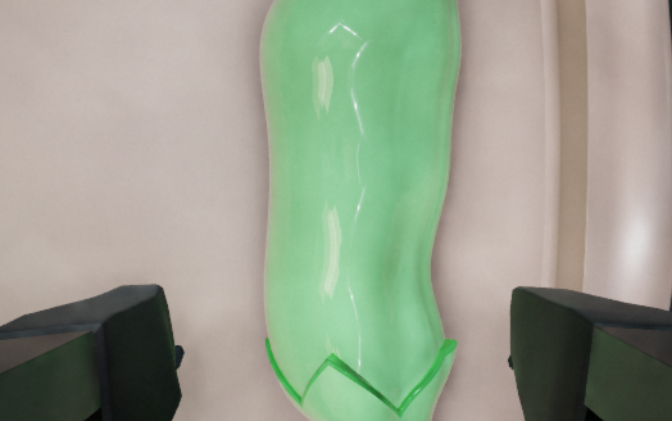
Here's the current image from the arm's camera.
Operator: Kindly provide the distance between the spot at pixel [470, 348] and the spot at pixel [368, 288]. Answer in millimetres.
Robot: 27 mm
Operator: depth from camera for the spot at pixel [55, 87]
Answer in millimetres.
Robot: 156 mm
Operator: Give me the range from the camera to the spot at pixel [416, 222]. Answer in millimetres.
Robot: 150 mm
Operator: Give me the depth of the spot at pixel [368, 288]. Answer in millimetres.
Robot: 146 mm
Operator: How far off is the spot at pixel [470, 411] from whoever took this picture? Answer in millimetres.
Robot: 166 mm
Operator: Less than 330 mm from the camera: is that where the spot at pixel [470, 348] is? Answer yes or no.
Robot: Yes
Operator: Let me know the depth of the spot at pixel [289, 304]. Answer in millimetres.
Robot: 150 mm
